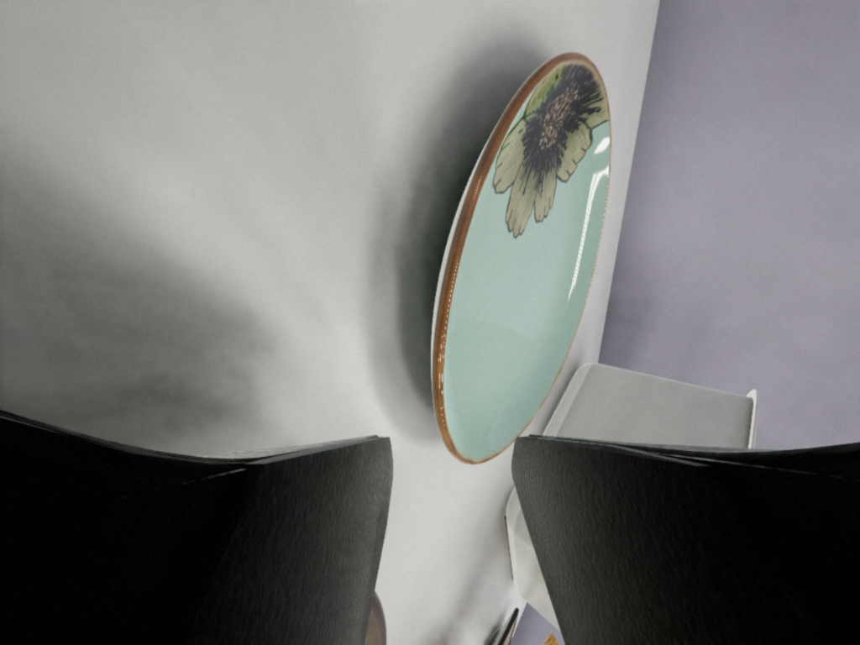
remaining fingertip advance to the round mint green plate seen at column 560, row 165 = 14 centimeters
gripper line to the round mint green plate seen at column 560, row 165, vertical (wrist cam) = up by 5 centimeters
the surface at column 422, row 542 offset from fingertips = left by 1 centimeter, down by 15 centimeters and forward by 6 centimeters
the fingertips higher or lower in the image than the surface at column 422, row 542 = higher
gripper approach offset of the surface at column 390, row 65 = 5 centimeters
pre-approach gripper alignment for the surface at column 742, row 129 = right by 27 centimeters and up by 8 centimeters
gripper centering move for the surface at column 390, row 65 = left by 1 centimeter and up by 8 centimeters
